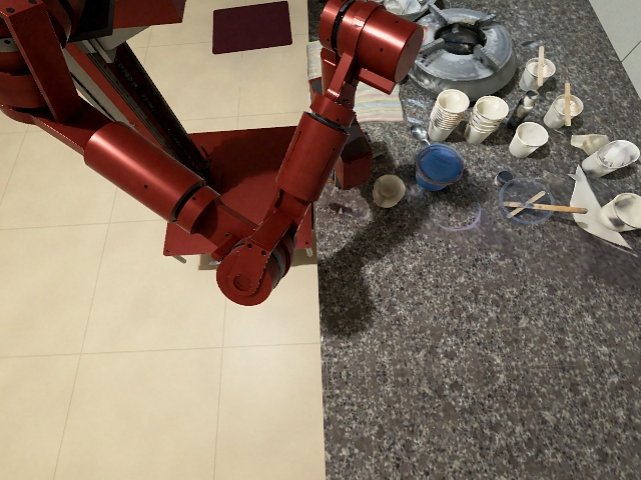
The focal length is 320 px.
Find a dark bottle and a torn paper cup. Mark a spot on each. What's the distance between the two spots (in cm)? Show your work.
Dark bottle: pixel (519, 112), depth ≈ 62.2 cm
Torn paper cup: pixel (589, 222), depth ≈ 58.2 cm
Offset in the image plane ≈ 24.0 cm
Depth offset = 62.2 − 58.2 = 4.0 cm
Total distance = √(offset in the image plane² + depth offset²) = √(24.0² + 4.0²) = 24.3 cm
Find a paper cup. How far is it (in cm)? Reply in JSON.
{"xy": [531, 75], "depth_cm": 66.2}
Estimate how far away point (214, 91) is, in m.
1.823
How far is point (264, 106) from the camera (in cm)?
176.2
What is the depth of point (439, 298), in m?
0.550
